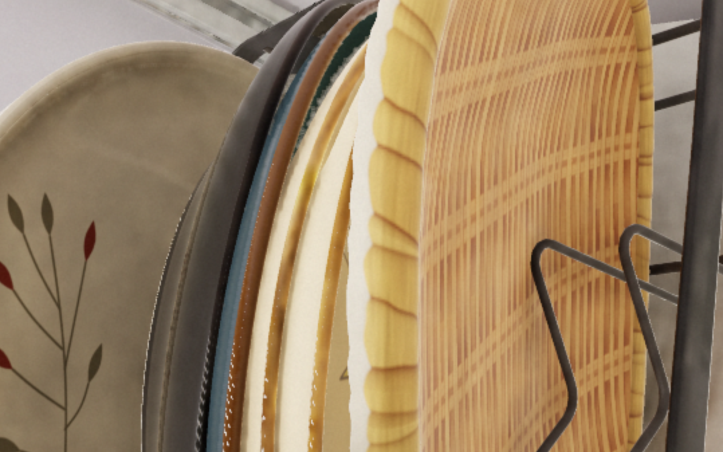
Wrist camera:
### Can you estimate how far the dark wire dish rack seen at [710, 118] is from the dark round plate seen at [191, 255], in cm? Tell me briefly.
My estimate is 11.5 cm.

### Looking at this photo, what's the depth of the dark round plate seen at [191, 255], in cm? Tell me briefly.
It's 23.1 cm away.

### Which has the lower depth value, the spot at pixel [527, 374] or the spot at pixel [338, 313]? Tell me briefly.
The spot at pixel [338, 313] is closer.

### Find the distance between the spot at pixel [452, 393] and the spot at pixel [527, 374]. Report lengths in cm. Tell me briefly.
5.8 cm or so.

